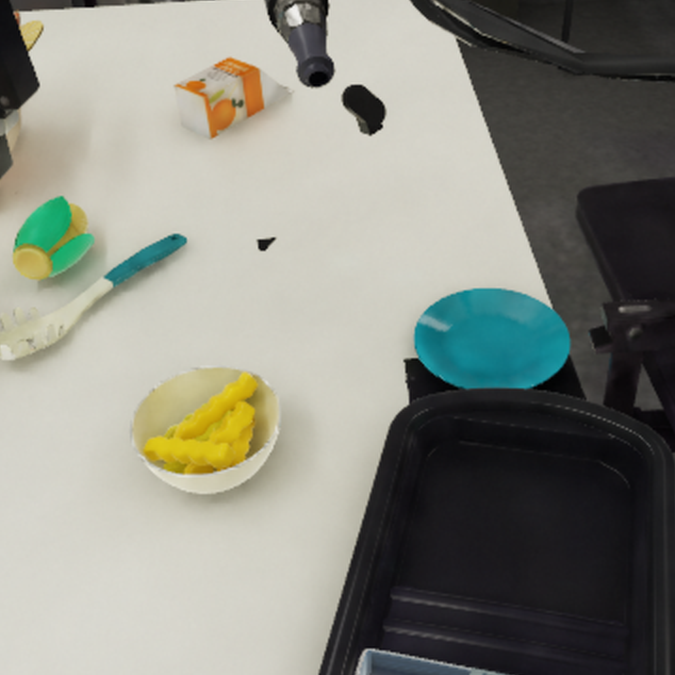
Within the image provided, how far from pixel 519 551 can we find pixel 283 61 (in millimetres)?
604

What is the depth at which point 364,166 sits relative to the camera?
777mm

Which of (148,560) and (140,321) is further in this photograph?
(140,321)

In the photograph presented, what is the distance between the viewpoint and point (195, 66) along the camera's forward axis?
929mm

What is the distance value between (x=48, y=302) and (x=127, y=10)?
50.1 cm

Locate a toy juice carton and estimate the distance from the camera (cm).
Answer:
(232, 80), 81.5 cm

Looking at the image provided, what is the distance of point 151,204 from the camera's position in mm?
753

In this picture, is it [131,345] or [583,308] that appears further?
[583,308]

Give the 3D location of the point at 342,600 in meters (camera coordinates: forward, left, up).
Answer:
(0.447, -0.002, -0.123)

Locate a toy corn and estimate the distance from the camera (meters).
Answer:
[53,219], 0.669 meters

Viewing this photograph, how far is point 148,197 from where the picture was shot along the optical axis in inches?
29.95

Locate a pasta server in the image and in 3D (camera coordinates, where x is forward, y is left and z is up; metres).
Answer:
(16, 334), at (0.634, 0.211, 0.002)

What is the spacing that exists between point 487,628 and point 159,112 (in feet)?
1.917

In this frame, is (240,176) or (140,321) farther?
(240,176)

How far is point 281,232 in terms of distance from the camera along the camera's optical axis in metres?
0.715

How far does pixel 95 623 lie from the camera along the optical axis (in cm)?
47.9

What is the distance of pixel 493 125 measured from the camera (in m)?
2.336

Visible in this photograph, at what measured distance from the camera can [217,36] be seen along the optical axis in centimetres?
97.8

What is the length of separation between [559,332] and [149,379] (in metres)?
0.263

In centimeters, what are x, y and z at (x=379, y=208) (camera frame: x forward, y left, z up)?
(73.1, -3.3, 10.1)

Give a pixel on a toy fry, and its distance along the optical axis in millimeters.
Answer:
[161,445], 521 millimeters

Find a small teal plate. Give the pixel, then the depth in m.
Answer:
(462, 353), 0.602 m
